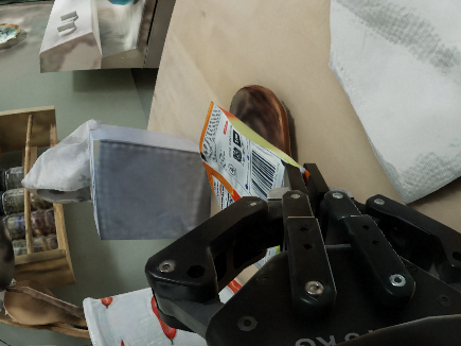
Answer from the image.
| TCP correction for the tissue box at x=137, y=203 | Left: 15 cm; down: 8 cm |
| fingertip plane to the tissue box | 11 cm |
